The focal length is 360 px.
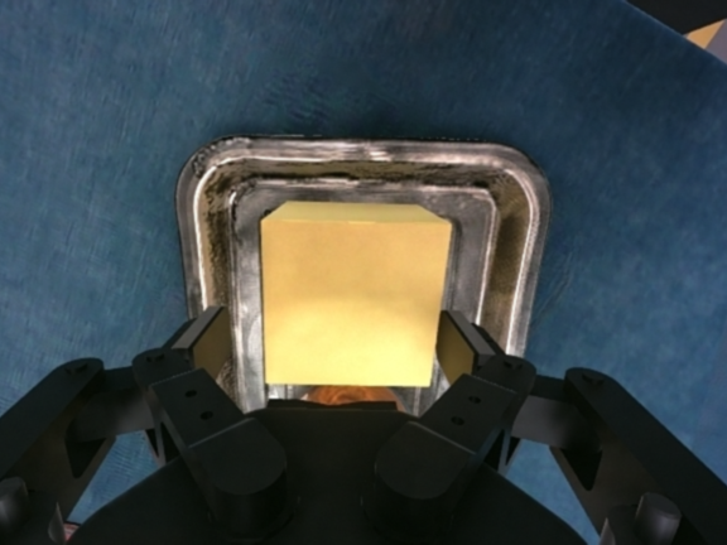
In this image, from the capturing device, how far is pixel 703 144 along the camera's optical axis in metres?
0.204

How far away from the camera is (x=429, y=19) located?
0.581 feet

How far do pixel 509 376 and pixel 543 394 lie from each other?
1.1cm

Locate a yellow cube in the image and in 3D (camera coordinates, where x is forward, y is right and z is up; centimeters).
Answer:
(364, 314), at (14.2, -0.1, -1.7)

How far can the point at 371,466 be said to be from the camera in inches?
2.70

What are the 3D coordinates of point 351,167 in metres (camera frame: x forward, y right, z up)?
(0.180, -0.007, 0.052)

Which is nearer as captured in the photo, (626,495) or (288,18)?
(626,495)

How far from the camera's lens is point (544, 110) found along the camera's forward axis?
193 mm

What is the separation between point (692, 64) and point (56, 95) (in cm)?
31.8

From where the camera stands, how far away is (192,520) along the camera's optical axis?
5.5 cm

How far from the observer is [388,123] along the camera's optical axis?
189 millimetres

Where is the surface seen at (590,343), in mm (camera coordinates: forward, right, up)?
(234, 135, -43)

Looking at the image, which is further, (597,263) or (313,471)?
(597,263)

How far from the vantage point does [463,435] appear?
0.070 m

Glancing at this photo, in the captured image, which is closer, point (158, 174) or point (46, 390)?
point (46, 390)

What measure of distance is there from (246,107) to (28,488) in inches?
6.82

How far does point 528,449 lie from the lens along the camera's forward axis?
25.5 cm

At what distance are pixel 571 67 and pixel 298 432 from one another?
0.687 feet
